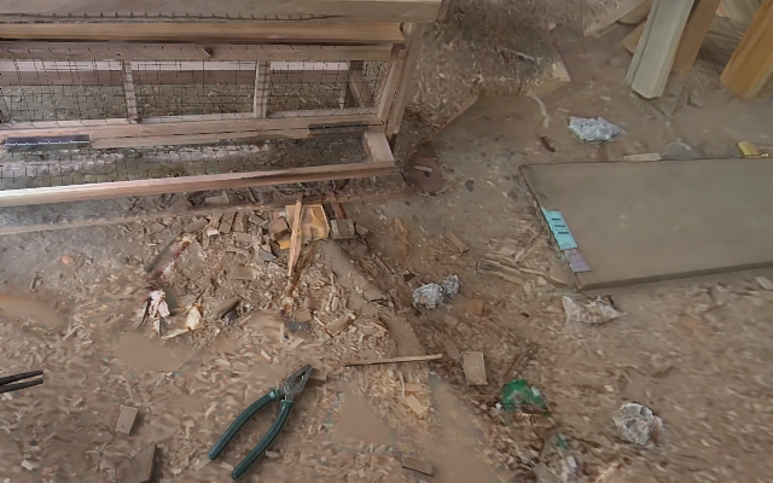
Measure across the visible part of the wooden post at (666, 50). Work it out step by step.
True size ≈ 13.2 cm
Opposite edges: (640, 39), (693, 62)
Size in the image = √((693 - 640)² + (62 - 39)²) = 58 px
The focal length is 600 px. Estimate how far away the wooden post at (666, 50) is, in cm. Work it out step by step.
Distance = focal length × true size / size in the image = 600 × 13.2 / 58 = 136.6 cm
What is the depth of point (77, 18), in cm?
64.7
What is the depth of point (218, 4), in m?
0.678
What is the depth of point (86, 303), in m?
0.855
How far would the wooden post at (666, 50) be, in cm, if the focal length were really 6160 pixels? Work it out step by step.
Distance = focal length × true size / size in the image = 6160 × 13.2 / 58 = 1401.9 cm
